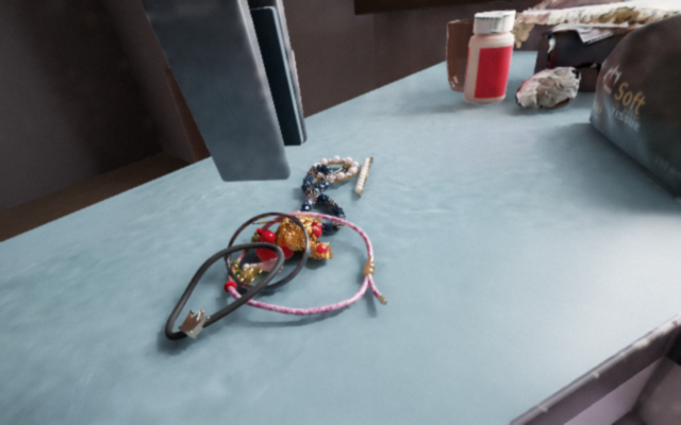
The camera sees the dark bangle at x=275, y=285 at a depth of sixteen centimetres.
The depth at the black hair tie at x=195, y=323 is fourteen centimetres.
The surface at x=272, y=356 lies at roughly thirteen centimetres from the camera.
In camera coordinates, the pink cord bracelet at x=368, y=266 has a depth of sixteen centimetres.
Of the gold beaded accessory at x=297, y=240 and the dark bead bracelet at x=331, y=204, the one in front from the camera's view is the gold beaded accessory.
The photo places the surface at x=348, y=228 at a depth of twenty centimetres.
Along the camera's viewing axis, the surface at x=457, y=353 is thirteen centimetres out.
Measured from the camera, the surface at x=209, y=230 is twenty-two centimetres away.
